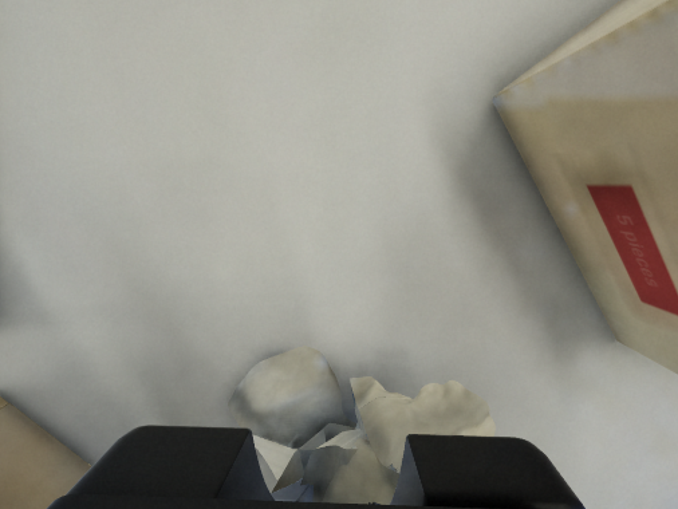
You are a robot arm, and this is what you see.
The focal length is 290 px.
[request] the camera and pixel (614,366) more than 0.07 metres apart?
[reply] Yes
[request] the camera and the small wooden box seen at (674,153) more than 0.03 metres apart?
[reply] Yes
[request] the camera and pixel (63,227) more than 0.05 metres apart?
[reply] Yes
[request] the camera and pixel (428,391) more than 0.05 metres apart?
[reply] Yes
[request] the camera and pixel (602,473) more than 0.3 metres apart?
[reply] No
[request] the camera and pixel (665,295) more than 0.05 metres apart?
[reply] Yes
